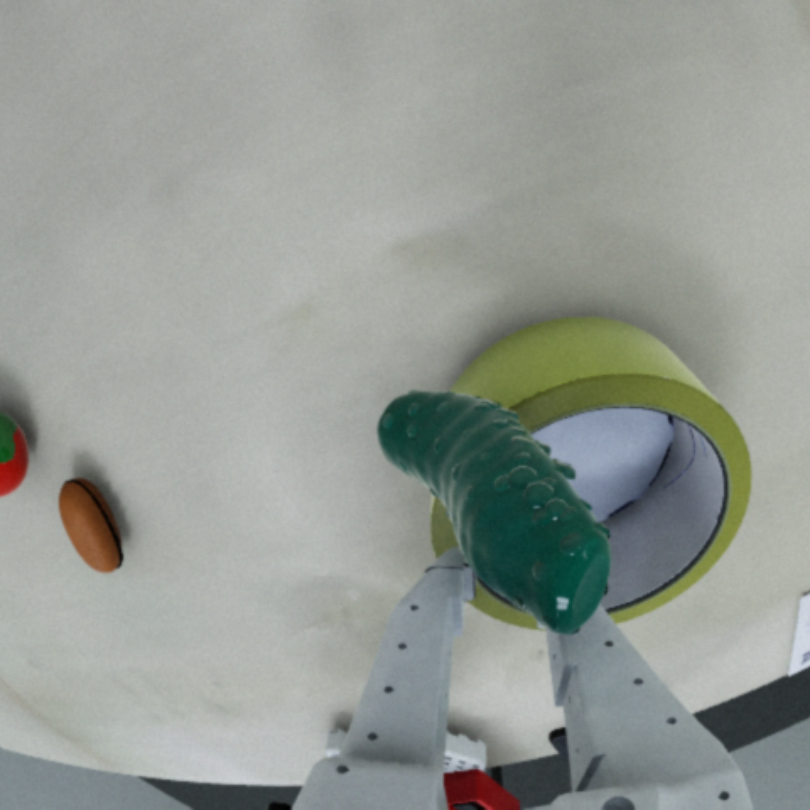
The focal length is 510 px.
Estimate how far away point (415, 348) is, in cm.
16.5
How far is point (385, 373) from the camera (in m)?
0.169
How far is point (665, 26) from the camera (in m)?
0.116
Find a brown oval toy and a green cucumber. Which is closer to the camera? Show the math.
Brown oval toy: pixel (100, 537), depth ≈ 18.2 cm
Green cucumber: pixel (529, 556), depth ≈ 7.1 cm
Comparison: 7.1 < 18.2
Closer to the camera: green cucumber
